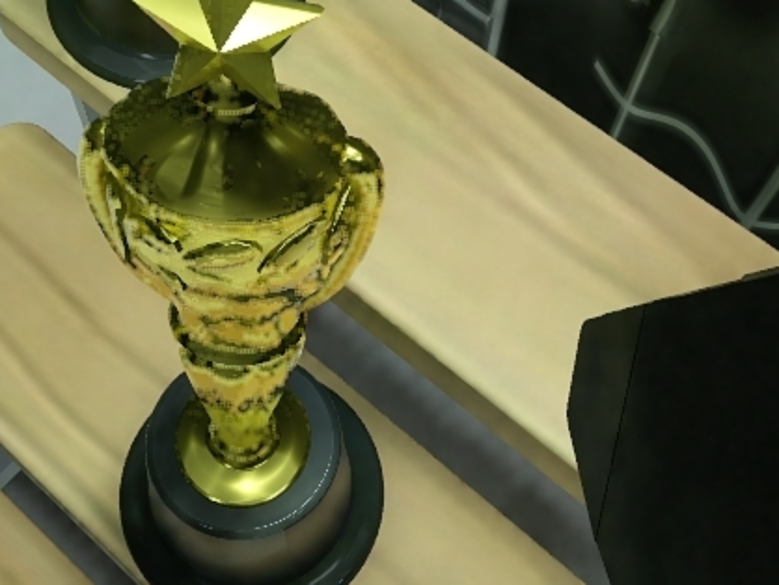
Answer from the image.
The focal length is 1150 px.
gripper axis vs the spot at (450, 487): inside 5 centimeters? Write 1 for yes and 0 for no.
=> 0
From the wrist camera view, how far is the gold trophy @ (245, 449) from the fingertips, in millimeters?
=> About 88 millimeters.
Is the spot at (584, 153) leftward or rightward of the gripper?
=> Pretty sure it's right.
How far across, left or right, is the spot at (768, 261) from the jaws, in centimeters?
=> Approximately 8.4 centimeters right.
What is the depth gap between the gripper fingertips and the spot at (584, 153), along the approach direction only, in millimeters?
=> Something like 99 millimeters.
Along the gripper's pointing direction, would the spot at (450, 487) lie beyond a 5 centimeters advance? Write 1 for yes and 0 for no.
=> 1
